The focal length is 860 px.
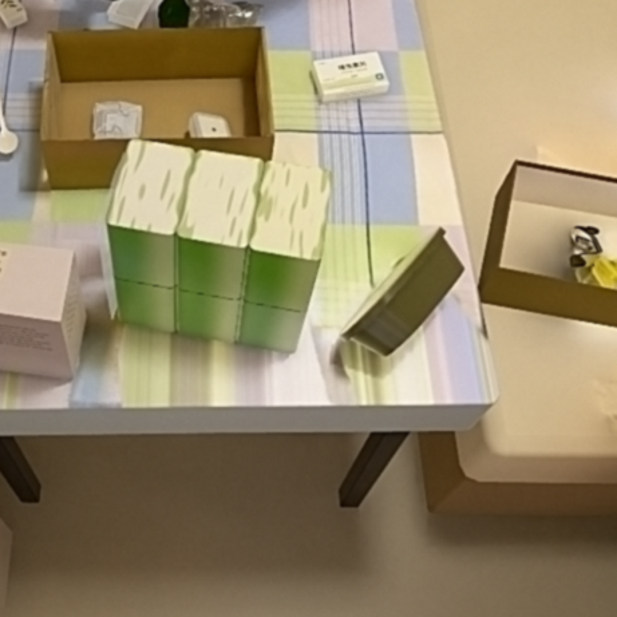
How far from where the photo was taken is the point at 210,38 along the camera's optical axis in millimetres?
1297

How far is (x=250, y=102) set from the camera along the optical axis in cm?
137.7

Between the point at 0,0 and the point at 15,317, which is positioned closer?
the point at 15,317

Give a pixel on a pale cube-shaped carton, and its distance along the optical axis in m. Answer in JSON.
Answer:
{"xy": [11, 304], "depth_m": 0.983}

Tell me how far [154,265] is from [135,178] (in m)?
0.110

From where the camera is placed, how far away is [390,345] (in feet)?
3.734

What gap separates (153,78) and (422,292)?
22.95 inches

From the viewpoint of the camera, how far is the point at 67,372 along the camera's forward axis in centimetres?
112.0

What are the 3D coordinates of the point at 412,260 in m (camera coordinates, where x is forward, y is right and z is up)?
(1.135, 0.133, 0.063)

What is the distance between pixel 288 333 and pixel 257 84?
45.8 centimetres

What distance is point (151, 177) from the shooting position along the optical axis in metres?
0.996

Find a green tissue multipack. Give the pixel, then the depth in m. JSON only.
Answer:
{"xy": [202, 214], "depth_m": 0.980}

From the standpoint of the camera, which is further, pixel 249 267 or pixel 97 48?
pixel 97 48

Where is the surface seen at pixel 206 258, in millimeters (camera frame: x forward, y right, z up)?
(1001, -119, 58)

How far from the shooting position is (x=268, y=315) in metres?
1.105

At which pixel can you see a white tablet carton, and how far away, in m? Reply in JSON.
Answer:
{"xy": [370, 71], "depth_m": 1.404}

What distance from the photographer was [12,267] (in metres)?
1.007

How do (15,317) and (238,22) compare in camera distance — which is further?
(238,22)

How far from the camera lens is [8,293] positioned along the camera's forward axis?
98.9 centimetres

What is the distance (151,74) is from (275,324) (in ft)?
1.678
